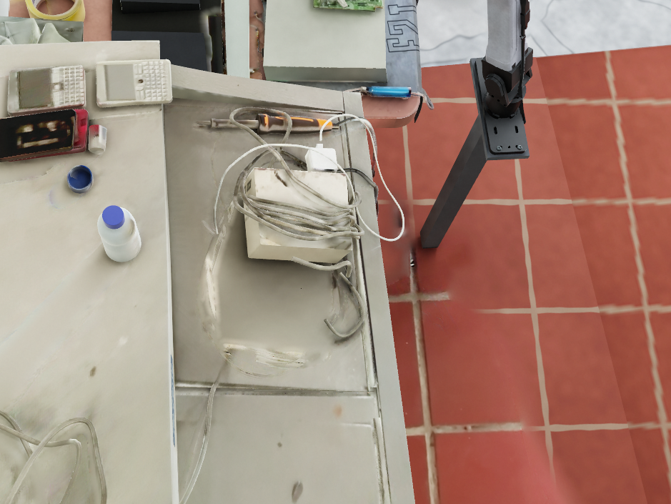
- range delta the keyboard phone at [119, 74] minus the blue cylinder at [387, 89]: -0.36 meters
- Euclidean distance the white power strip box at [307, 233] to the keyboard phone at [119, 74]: 0.37 meters
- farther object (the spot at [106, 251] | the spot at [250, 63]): The spot at [250, 63]
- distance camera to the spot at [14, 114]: 1.46 meters
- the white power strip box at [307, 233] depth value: 1.49 meters
